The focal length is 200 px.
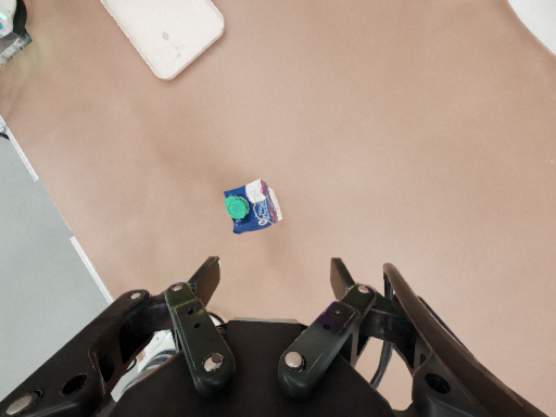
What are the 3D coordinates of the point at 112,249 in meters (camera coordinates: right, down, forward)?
(-0.456, 0.112, 0.537)

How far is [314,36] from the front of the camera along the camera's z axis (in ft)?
1.558

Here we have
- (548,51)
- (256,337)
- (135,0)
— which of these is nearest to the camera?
(256,337)

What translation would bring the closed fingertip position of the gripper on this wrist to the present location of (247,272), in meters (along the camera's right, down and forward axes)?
(-0.079, 0.119, 0.339)

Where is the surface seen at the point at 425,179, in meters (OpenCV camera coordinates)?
(0.345, -0.067, 0.457)

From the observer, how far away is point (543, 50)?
0.422m

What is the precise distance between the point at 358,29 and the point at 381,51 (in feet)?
0.249

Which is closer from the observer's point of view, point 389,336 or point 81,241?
point 389,336

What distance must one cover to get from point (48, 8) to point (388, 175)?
102.3cm

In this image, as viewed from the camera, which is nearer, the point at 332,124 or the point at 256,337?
the point at 256,337

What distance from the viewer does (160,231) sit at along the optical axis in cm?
52.3

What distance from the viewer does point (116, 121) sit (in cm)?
52.9

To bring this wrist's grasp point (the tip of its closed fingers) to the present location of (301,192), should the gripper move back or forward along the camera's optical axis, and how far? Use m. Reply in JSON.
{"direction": "forward", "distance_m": 0.322}

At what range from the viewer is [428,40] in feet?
1.478

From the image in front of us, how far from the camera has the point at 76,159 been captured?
543 mm

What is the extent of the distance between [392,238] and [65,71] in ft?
3.205

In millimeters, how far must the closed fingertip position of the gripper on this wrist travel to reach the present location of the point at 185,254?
438

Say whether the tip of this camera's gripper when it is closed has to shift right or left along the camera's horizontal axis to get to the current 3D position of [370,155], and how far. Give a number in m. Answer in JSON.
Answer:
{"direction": "right", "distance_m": 0.223}

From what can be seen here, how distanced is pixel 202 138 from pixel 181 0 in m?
0.357

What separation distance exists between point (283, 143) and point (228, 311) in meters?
0.453

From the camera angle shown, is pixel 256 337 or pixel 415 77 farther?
pixel 415 77

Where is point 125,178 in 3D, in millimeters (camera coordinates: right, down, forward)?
(-414, -81, 530)

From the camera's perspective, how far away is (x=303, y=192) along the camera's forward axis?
48.4cm

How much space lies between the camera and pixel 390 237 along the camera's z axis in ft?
1.531

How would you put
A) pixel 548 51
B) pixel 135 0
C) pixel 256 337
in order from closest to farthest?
pixel 256 337 → pixel 548 51 → pixel 135 0

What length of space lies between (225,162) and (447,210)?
0.547 m

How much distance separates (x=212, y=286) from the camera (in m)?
0.138
